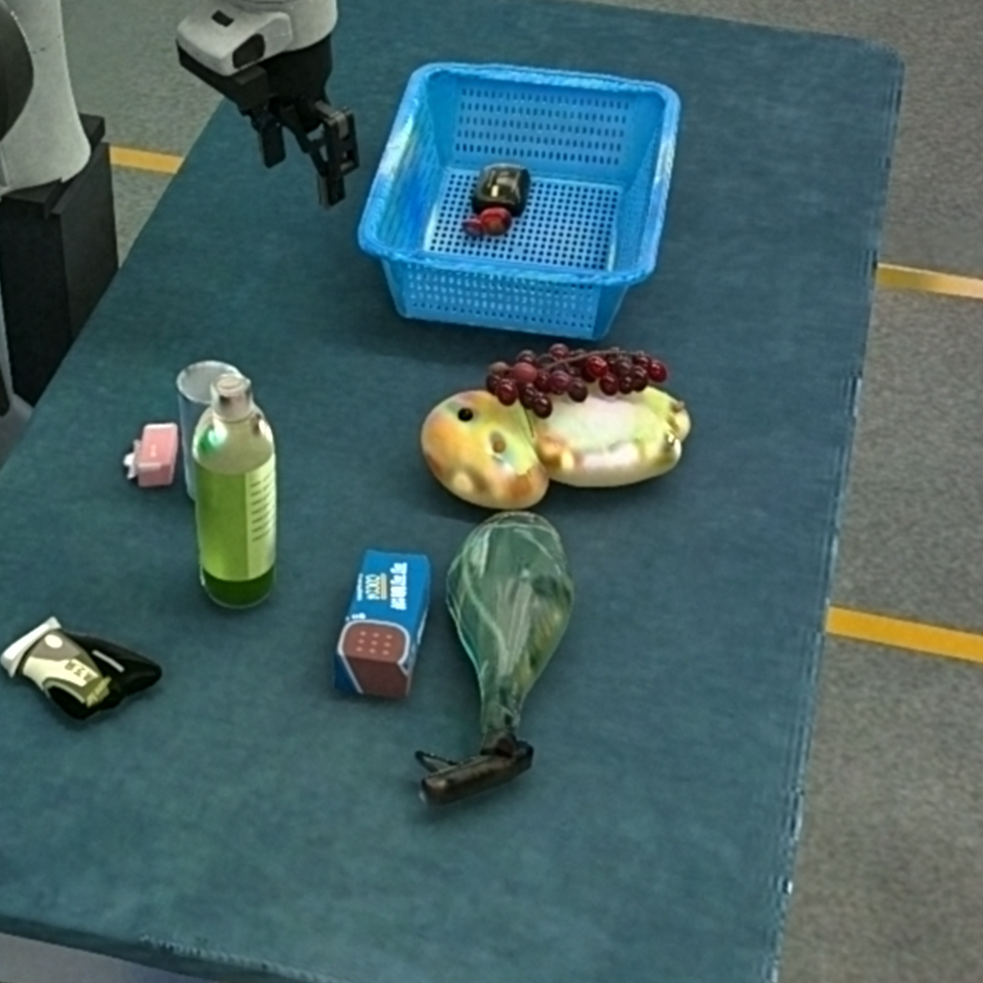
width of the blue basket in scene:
0.9 ft
